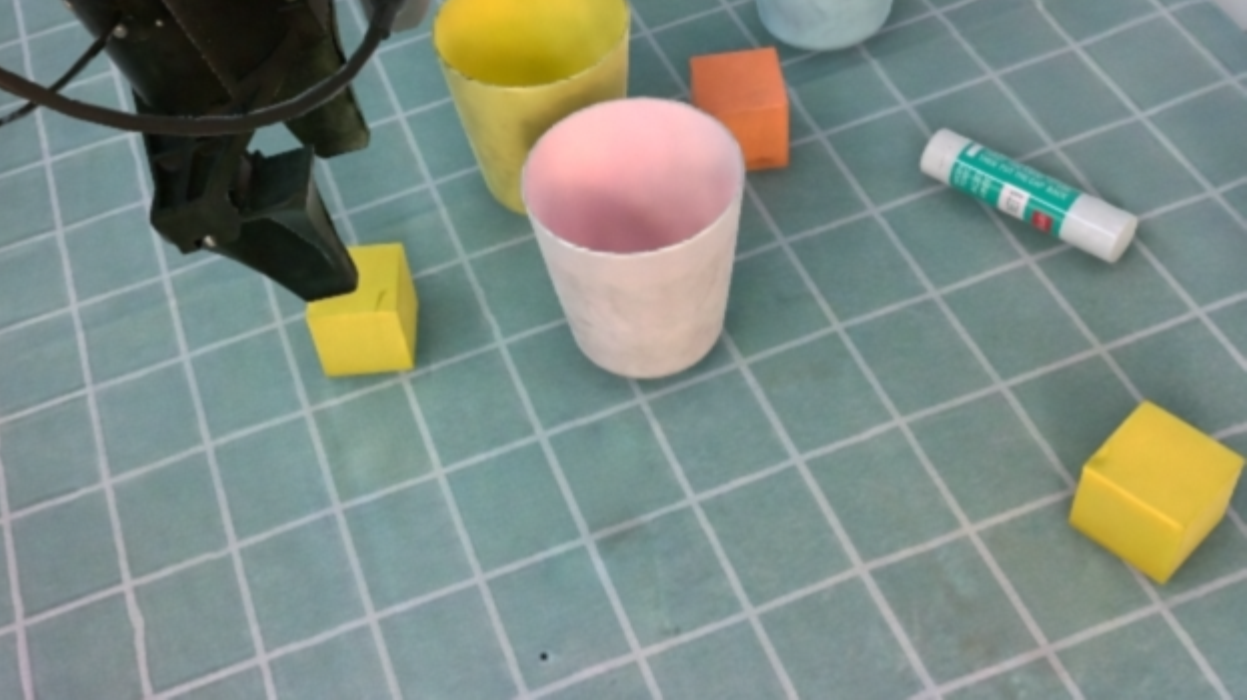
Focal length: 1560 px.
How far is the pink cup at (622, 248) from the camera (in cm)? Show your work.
Actual span ≈ 10.0 cm
Edges: (607, 369), (643, 96)
Span in pixels = √((643 - 607)² + (369 - 96)²) = 275 px
Distance = focal length · actual span / span in pixels = 1560 · 10.0 / 275 = 56.7 cm
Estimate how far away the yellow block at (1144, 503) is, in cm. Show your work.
Actual span ≈ 4.8 cm
Edges: (1112, 553), (1194, 428)
Span in pixels = √((1194 - 1112)² + (553 - 428)²) = 149 px
Distance = focal length · actual span / span in pixels = 1560 · 4.8 / 149 = 50.3 cm
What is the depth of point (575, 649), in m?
0.51
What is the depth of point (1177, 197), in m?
0.59
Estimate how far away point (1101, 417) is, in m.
0.54
